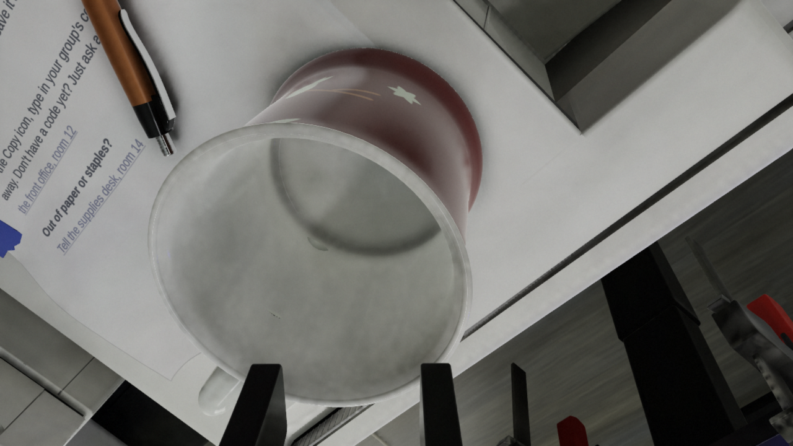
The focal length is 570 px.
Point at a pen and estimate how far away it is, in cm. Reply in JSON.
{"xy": [111, 36], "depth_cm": 22.1}
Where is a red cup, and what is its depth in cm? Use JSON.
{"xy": [294, 207], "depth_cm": 24.6}
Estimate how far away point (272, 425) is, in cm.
12.6
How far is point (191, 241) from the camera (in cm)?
17.4
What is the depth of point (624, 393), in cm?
149.1
